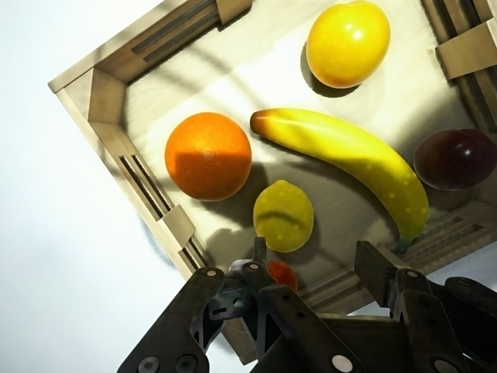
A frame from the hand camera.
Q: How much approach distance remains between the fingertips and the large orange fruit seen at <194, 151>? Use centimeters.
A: 1.6 cm
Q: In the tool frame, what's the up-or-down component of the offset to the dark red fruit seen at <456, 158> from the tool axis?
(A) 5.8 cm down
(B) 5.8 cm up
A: (B)
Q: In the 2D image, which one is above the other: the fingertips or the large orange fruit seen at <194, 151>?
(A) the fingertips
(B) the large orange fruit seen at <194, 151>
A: (B)
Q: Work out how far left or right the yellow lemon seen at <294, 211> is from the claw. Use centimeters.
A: 0.4 cm to the left
